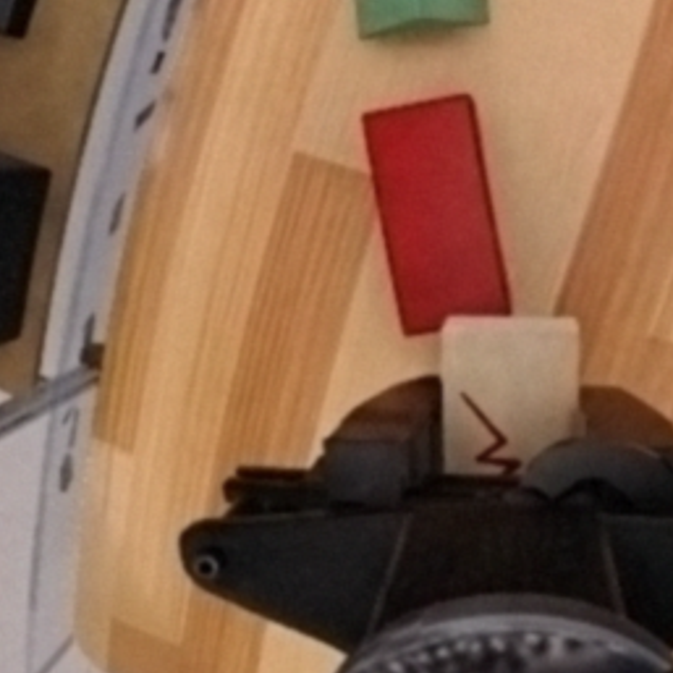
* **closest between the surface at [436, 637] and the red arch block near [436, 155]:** surface at [436, 637]
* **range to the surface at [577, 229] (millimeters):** 220
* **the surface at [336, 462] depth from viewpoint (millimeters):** 128
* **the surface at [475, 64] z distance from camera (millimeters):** 216
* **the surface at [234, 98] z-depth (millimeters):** 235
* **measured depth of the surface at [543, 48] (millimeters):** 211
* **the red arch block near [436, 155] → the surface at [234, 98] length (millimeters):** 76
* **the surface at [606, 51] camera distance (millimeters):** 207
